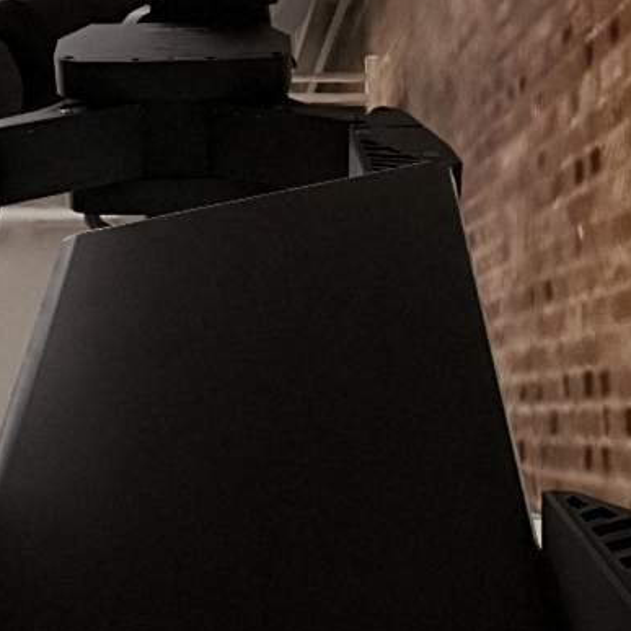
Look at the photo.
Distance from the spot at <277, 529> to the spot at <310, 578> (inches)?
0.4 inches
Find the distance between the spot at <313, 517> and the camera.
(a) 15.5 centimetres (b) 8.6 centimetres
a
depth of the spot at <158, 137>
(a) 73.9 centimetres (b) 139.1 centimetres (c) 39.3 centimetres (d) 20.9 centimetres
c
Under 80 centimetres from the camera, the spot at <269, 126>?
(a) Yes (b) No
a
